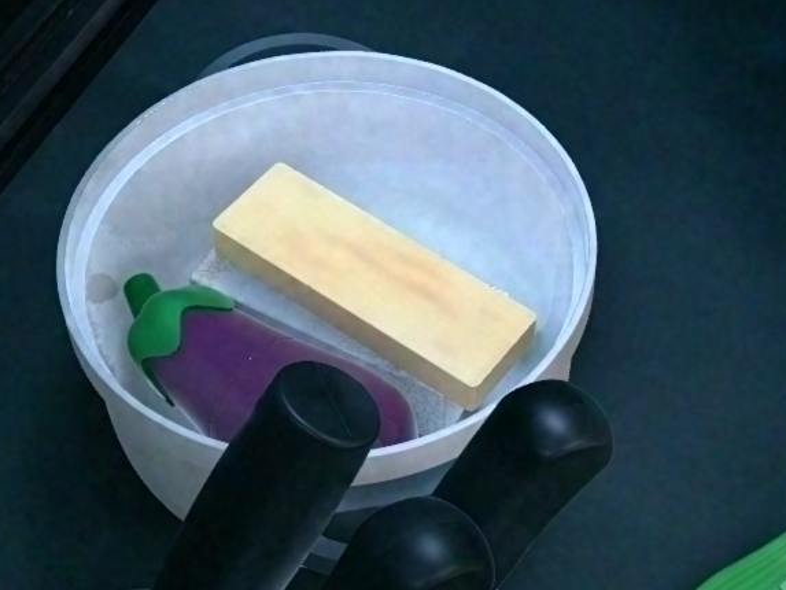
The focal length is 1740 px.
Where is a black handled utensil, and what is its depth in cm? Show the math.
Position in the image: (250, 515)
Endpoints: (206, 482), (304, 560)
Apparent span = √((304 - 206)² + (560 - 482)²) = 125 px
True span ≈ 1.5 cm
Depth = focal length × true span / apparent span = 1740 × 1.5 / 125 = 20.9 cm
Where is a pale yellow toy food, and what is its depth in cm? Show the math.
Position in the image: (393, 292)
Endpoints: (238, 197), (511, 368)
Apparent span = √((511 - 238)² + (368 - 197)²) = 322 px
True span ≈ 7.7 cm
Depth = focal length × true span / apparent span = 1740 × 7.7 / 322 = 41.6 cm
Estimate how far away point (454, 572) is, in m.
0.191
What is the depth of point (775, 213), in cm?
45.5
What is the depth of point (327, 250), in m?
0.397
